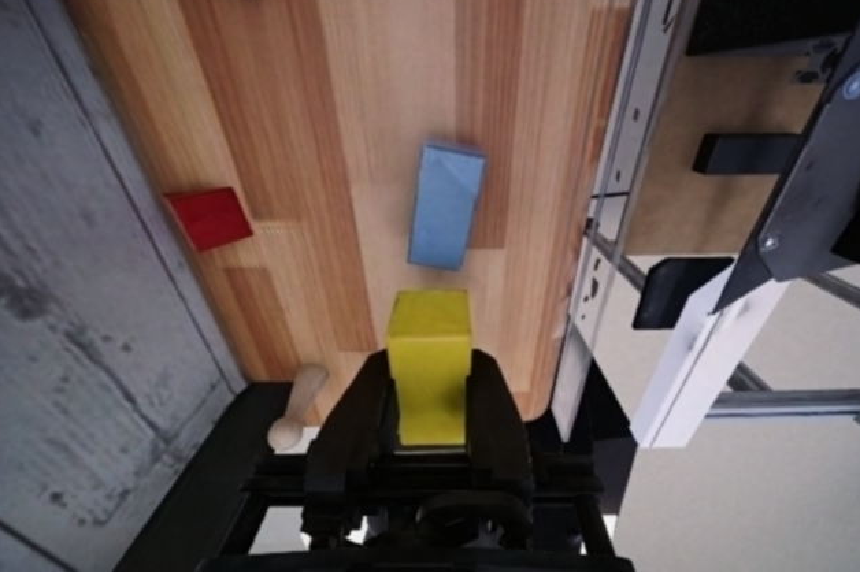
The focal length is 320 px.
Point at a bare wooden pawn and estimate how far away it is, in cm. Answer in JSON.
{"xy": [286, 439], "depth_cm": 19.6}
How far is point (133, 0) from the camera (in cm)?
13.5
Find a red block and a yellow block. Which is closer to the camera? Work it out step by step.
Red block: pixel (191, 208), depth: about 16.4 cm
Yellow block: pixel (434, 337), depth: about 10.3 cm
Depths: 10.3 < 16.4
Closer to the camera: yellow block
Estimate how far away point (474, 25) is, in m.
0.142
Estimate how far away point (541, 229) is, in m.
0.192
